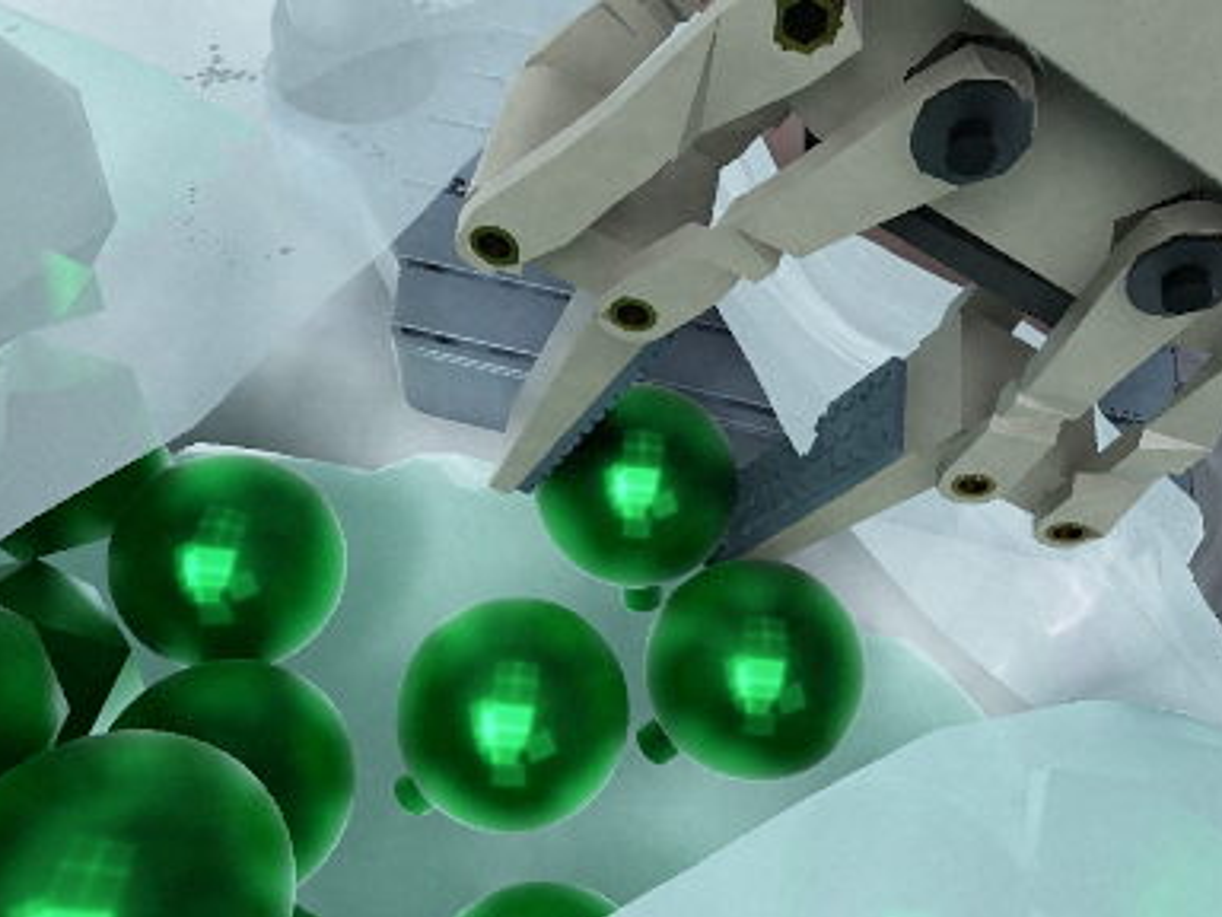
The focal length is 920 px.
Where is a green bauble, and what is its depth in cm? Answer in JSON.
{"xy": [622, 520], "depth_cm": 15.6}
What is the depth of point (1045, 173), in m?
0.091
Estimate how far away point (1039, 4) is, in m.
0.069
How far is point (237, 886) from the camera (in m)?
0.098
